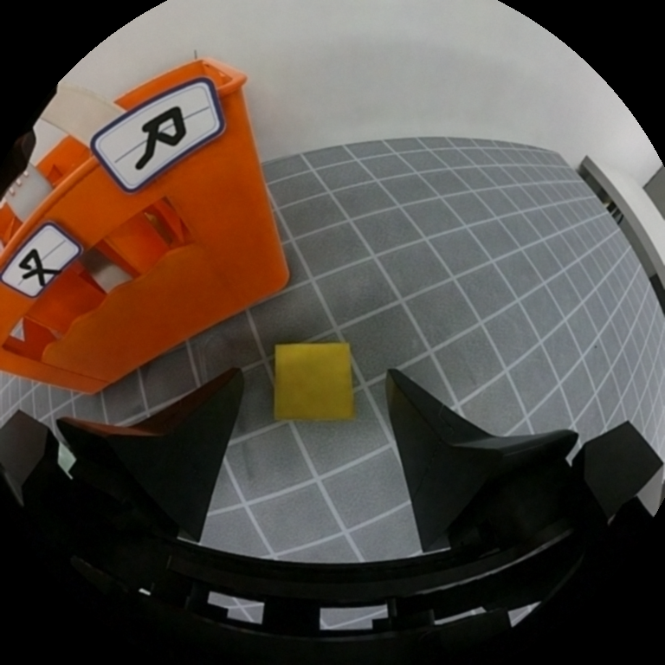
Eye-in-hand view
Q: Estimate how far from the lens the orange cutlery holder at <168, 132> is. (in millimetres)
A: 44 millimetres
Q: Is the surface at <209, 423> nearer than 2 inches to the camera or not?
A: no
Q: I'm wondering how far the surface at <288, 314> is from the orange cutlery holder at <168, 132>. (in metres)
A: 0.125 metres
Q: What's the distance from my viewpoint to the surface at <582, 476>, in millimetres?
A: 26 millimetres
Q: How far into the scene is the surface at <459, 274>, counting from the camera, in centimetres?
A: 17.2 centimetres
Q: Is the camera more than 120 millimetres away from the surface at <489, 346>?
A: yes
